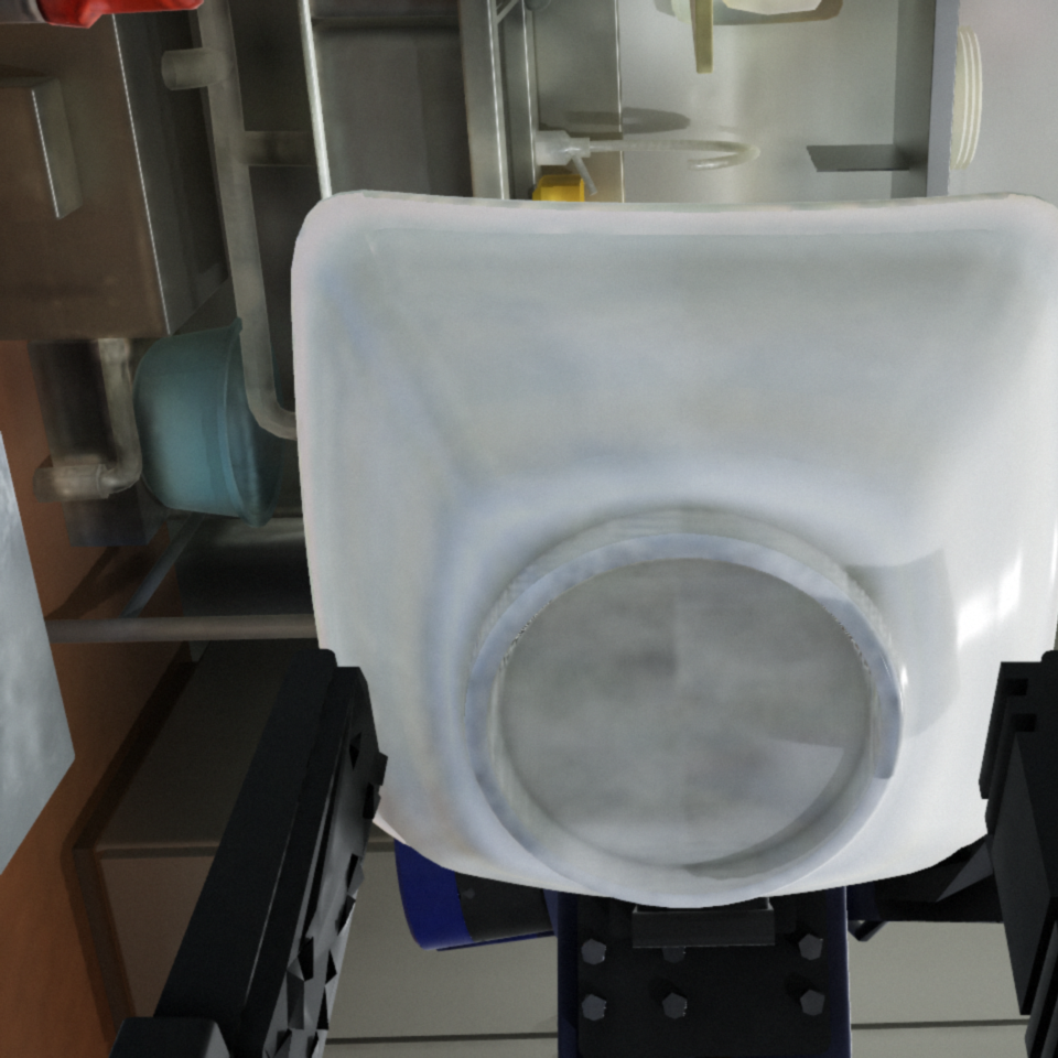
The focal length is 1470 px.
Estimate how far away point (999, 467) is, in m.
0.14
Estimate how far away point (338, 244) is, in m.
0.15
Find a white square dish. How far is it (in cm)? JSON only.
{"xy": [748, 546], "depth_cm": 12.6}
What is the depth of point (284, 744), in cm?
12.0
